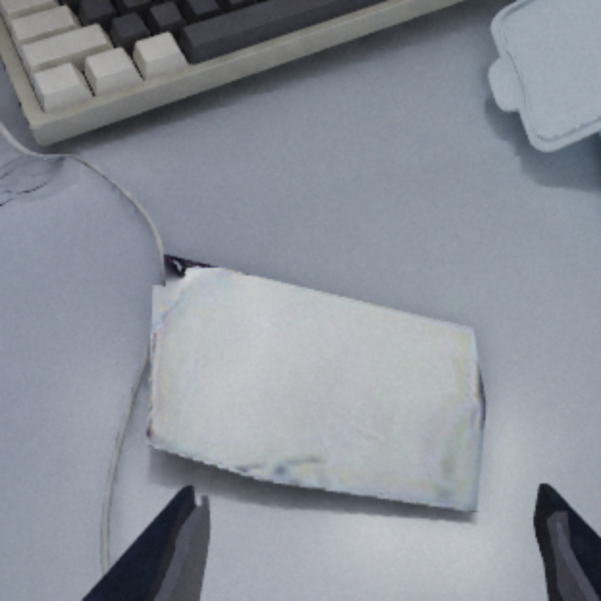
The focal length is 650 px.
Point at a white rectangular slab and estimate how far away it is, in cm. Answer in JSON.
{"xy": [245, 397], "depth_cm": 21.5}
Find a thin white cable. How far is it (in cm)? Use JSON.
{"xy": [130, 409], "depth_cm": 22.2}
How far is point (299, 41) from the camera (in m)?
0.337
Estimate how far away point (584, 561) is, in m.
0.083
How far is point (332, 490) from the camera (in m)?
0.200
